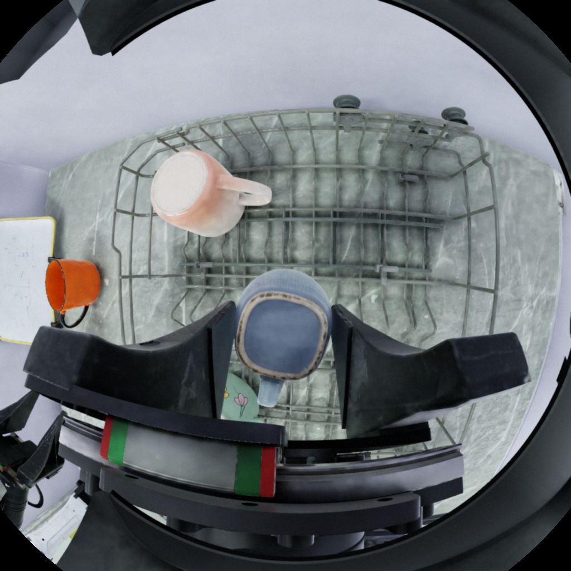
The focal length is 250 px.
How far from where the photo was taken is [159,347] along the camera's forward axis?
7.2 cm

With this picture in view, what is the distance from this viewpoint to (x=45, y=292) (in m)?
0.375

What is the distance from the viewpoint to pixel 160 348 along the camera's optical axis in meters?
0.069

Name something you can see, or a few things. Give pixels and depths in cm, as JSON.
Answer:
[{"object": "dark wire dish rack", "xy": [347, 104], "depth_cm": 19.9}, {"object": "blue-grey cup", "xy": [272, 319], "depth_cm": 11.6}, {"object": "orange cup", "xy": [81, 284], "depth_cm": 32.3}]

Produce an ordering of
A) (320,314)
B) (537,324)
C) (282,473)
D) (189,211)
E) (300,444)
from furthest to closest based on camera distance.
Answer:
(537,324)
(189,211)
(320,314)
(300,444)
(282,473)

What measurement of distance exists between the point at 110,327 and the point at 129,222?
0.197 meters

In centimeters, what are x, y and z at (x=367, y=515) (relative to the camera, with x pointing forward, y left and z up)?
(2.2, -1.1, -3.0)

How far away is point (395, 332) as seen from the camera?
293 mm

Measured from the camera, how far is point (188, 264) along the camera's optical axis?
32.3 centimetres

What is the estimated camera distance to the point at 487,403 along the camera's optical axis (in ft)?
0.891

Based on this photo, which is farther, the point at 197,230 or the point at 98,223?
the point at 98,223

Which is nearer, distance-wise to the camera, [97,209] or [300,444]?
[300,444]

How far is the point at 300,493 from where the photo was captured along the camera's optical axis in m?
0.029

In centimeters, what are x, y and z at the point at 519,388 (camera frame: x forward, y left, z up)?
(25.7, -39.0, -17.2)

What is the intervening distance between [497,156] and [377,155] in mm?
200

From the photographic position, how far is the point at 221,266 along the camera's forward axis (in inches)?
12.89

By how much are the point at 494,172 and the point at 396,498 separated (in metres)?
0.411

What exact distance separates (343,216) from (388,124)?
151mm
